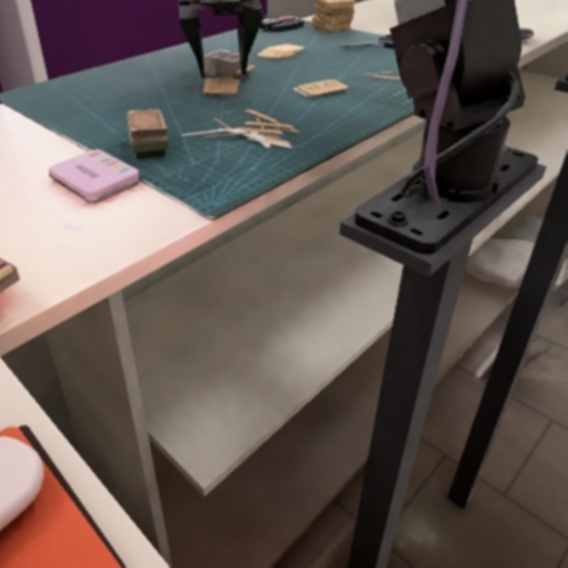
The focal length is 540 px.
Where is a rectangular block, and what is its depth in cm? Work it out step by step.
Location: (142, 136)
Opposite edges: (128, 135), (167, 130)
Span in pixels = √((167 − 128)² + (135 − 130)²) = 39 px
Actual span ≈ 3.8 cm
Distance = focal length × actual span / span in pixels = 540 × 3.8 / 39 = 52.6 cm
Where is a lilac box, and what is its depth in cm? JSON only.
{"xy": [94, 166], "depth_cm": 52.5}
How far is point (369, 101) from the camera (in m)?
0.674
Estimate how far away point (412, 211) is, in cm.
42.7
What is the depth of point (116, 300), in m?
0.611
